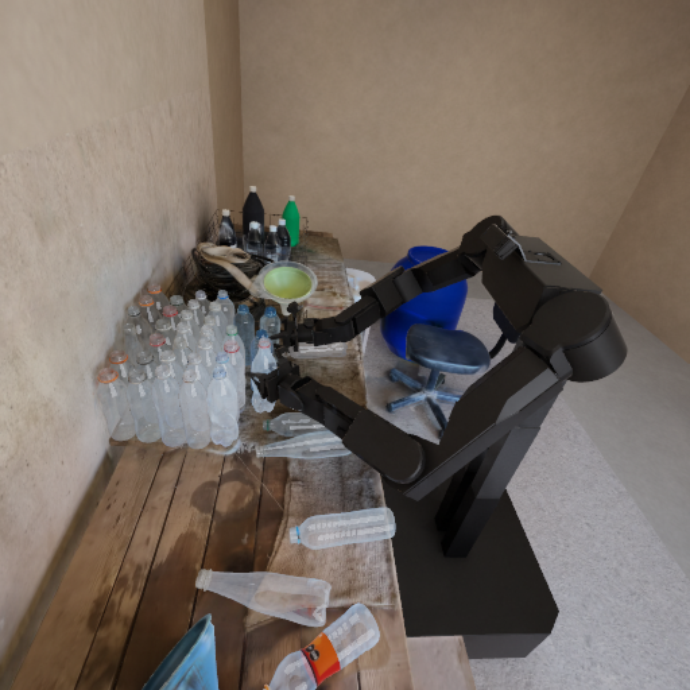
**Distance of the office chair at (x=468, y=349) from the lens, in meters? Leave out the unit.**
2.1

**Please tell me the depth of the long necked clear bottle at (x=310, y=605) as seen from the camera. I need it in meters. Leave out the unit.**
0.7

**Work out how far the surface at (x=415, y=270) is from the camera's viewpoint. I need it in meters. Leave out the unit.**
1.2

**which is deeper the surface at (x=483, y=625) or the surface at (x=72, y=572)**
surface at (x=483, y=625)

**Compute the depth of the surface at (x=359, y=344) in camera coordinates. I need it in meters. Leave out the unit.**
1.4

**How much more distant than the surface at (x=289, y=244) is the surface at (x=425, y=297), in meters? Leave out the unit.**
0.5

